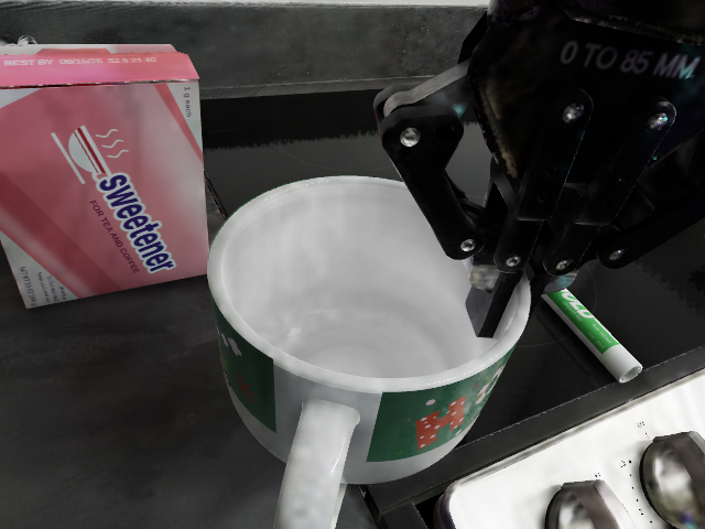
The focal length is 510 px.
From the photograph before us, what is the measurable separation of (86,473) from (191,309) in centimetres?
12.6

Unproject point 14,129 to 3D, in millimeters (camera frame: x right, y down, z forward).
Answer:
(-180, -72, 272)

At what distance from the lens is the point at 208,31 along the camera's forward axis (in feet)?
2.05

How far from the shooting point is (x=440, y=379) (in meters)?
0.15

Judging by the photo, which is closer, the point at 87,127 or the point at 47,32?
the point at 87,127

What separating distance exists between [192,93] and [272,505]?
9.16 inches

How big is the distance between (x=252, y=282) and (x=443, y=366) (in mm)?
101

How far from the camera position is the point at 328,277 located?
0.27 m

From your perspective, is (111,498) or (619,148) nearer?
(619,148)

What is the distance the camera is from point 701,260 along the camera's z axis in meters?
0.48

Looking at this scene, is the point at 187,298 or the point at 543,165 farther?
the point at 187,298

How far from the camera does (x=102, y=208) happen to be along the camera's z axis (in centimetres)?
32.0

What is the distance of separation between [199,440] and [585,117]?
0.813ft

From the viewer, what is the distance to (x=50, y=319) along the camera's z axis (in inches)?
13.29

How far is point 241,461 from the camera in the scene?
10.97 inches

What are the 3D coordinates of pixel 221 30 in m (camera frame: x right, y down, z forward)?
(-0.160, -0.287, 0.630)

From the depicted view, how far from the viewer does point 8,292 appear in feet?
1.15

